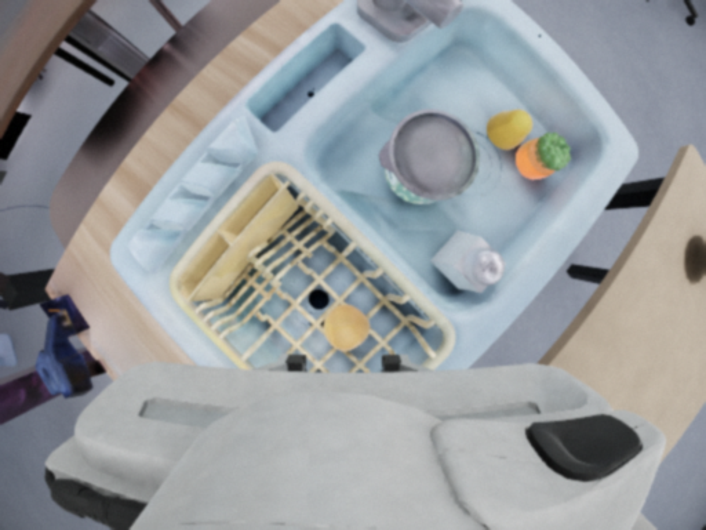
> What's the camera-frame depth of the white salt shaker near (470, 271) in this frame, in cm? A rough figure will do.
22
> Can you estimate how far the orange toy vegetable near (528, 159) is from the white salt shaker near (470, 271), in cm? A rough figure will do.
12
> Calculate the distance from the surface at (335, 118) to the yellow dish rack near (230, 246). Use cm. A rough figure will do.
12
